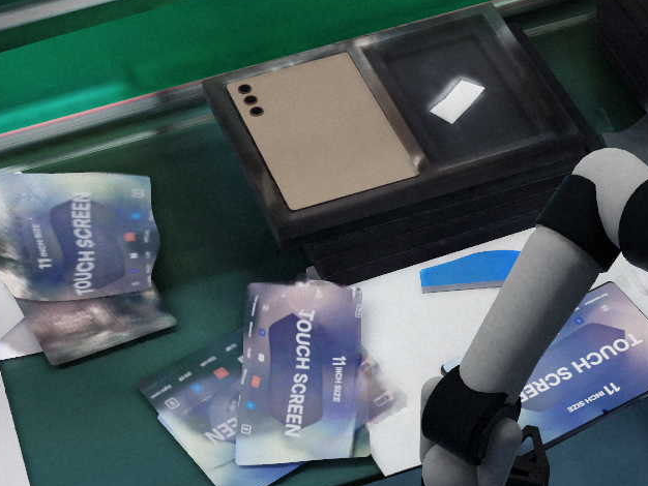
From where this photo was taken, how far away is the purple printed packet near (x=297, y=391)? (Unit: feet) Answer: About 9.6 feet.
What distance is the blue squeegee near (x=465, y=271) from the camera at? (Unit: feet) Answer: About 10.0 feet.
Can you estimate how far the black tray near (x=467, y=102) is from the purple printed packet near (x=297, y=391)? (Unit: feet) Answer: About 1.5 feet.
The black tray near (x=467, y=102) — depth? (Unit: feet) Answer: About 10.2 feet.
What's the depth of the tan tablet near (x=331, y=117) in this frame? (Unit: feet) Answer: About 10.1 feet.
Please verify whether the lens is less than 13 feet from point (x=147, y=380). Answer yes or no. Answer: Yes.
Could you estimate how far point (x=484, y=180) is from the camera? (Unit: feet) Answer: About 9.9 feet.
